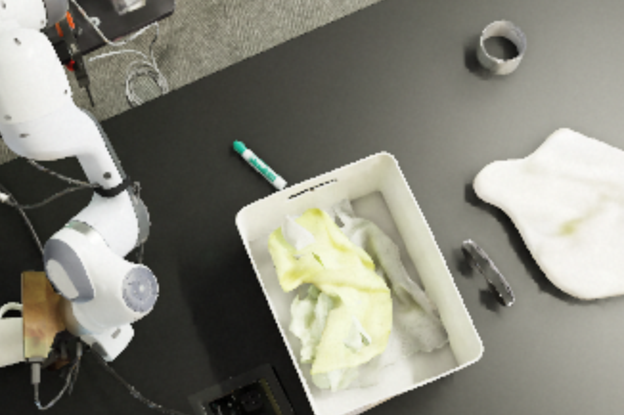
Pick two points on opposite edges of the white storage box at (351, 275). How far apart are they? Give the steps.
Physical size ≈ 40.0 cm
Endpoints: (308, 179), (404, 391)
Size in the image = √((404 − 308)² + (391 − 179)²) = 233 px
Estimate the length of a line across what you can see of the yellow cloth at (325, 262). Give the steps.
Physical size ≈ 28.8 cm
Endpoints: (307, 208), (360, 362)
Size in the image = √((360 − 307)² + (362 − 208)²) = 163 px
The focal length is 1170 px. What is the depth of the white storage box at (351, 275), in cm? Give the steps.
Distance from the camera = focal length × physical size ÷ size in the image = 1170 × 40.0 ÷ 233 = 200.9 cm
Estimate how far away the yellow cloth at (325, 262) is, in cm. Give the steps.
Distance from the camera = focal length × physical size ÷ size in the image = 1170 × 28.8 ÷ 163 = 206.7 cm
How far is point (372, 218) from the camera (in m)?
2.109
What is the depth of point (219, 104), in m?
2.188
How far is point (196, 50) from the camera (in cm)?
302.4
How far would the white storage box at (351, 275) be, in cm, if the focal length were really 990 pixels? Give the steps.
Distance from the camera = focal length × physical size ÷ size in the image = 990 × 40.0 ÷ 233 = 170.0 cm
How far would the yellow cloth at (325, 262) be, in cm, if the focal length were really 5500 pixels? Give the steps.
Distance from the camera = focal length × physical size ÷ size in the image = 5500 × 28.8 ÷ 163 = 971.8 cm
